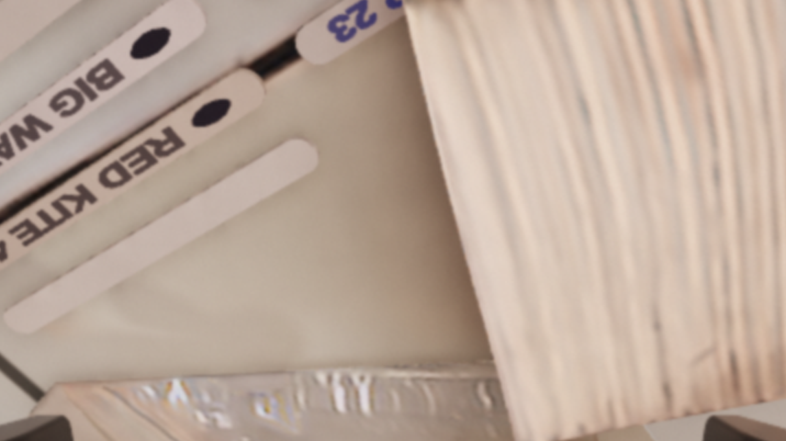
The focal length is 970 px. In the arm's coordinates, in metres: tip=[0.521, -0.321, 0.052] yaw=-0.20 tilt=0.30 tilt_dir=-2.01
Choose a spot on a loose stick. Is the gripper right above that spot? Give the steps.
Loose stick: at (371, 0)
Going straight down, the gripper lands at: (432, 56)
Error right in the image ≈ -0.013 m
Error up in the image ≈ 0.013 m
Image right, in the arm's axes = (cos(yaw), sin(yaw)) = (cos(-0.20), sin(-0.20)) = (0.980, -0.199)
Image up, in the arm's axes = (-sin(yaw), cos(yaw)) = (0.199, 0.980)
Move = error right × image right + error up × image up = -0.013 × (0.980, -0.199) + 0.013 × (0.199, 0.980) = (-0.010, 0.015) m
New position = tip + move = (0.521, -0.321) + (-0.010, 0.015) = (0.511, -0.306) m
Length of the move = √((-0.010)² + 0.015²) = 0.018 m
Lined up (within 0.02 m)? 0.018 < 0.02, so yes
